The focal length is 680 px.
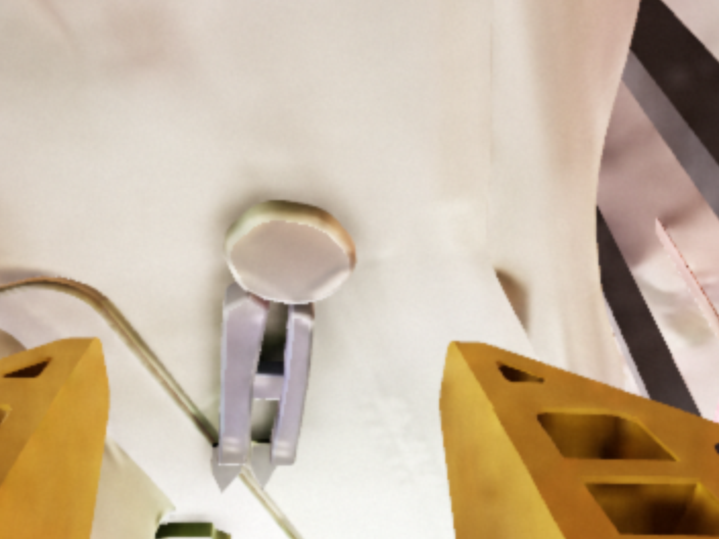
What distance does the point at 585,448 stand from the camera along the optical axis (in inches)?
3.32

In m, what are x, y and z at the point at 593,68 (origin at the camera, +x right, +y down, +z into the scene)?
(0.041, -0.037, 0.126)

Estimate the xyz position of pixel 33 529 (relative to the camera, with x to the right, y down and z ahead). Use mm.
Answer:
(-33, 26, 69)

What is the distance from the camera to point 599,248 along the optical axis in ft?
3.247

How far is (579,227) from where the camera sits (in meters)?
0.157

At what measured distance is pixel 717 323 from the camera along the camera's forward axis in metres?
1.047

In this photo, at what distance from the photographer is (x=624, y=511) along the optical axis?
0.233ft

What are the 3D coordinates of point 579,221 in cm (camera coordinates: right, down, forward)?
(4.6, -1.2, 15.6)

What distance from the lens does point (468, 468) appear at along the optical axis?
0.298 feet

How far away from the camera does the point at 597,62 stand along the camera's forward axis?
0.410 ft

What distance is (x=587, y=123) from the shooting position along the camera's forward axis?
134 mm

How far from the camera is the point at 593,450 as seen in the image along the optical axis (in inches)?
3.33
